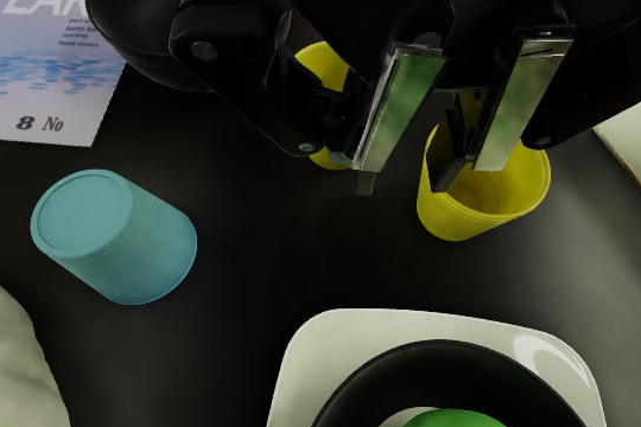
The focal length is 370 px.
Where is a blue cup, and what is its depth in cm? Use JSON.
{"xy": [139, 237], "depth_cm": 21.9}
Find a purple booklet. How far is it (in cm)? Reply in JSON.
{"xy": [42, 46], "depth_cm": 37.1}
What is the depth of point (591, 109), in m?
0.11
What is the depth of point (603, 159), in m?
0.33
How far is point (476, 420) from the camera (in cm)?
18.6
